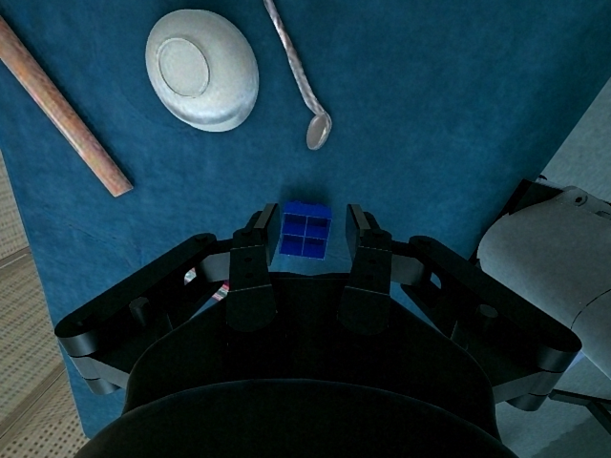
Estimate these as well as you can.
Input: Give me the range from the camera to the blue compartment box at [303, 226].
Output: 35.8 centimetres
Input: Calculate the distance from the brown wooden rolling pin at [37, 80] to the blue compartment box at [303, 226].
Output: 35.3 centimetres
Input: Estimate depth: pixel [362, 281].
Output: 7.4 centimetres
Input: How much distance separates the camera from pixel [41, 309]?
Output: 106.9 centimetres
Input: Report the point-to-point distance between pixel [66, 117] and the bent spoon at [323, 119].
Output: 31.2 centimetres
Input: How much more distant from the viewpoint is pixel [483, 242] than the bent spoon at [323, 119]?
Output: 5.5 centimetres
